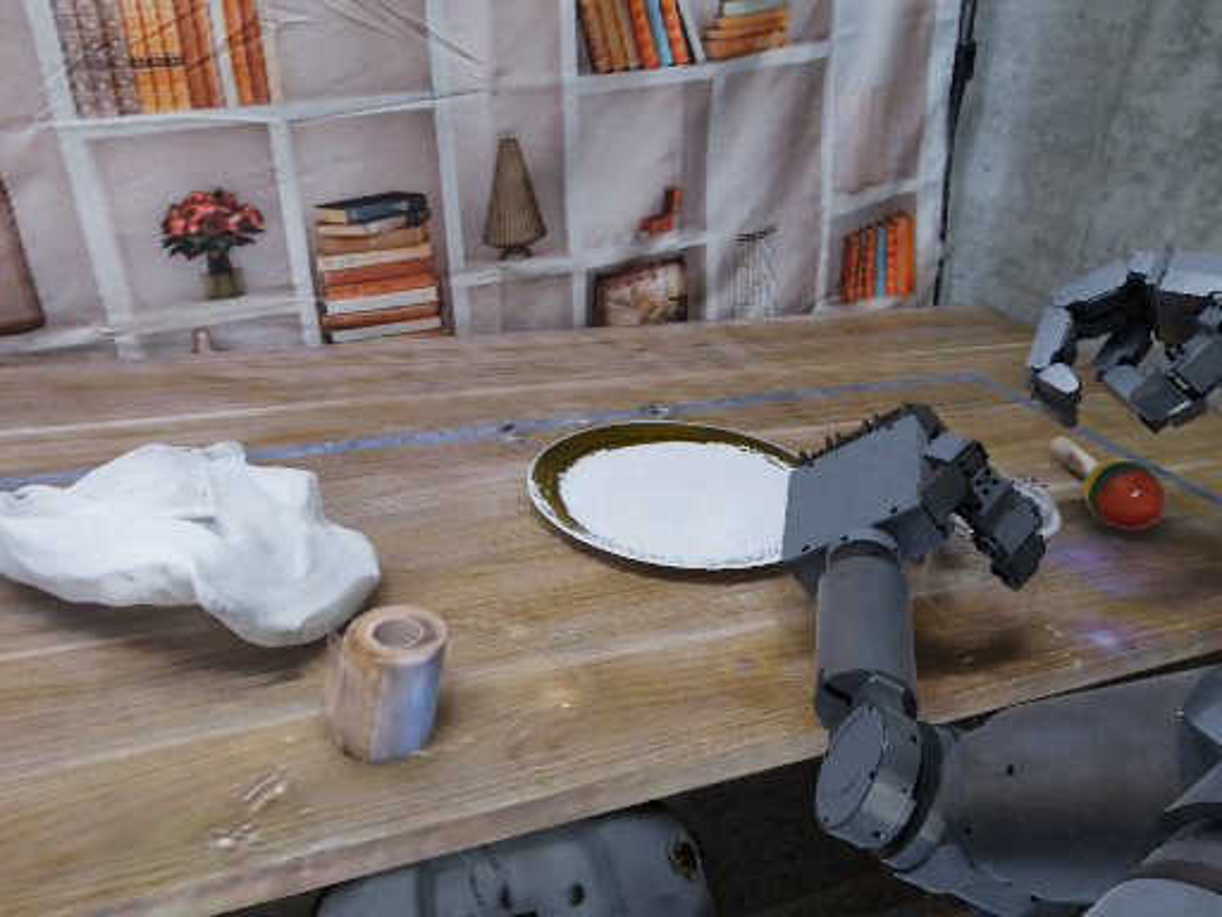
From the image, the width of the tape roll at (373, 650) is estimated at 6.5 cm.
Between the white cloth and the white plate, the one that lies farther from the camera is the white plate.
Measured from the camera, the tape roll at (373, 650) is 52.4 cm away.
